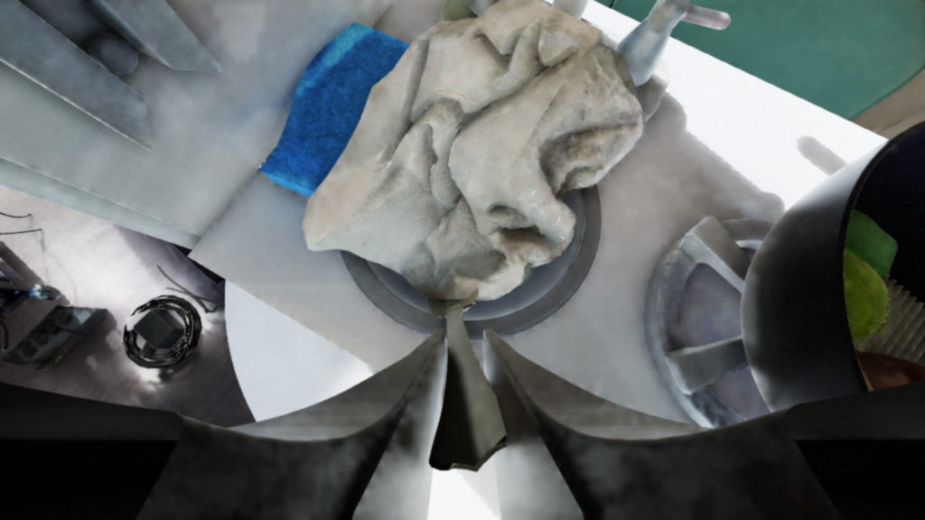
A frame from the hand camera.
To line the gripper up with the crumpled cloth at x=564, y=111, it needs to move 5.0cm right.
Along where the gripper points, the separation between its tips and the crumpled cloth at x=564, y=111 is 9.3cm.
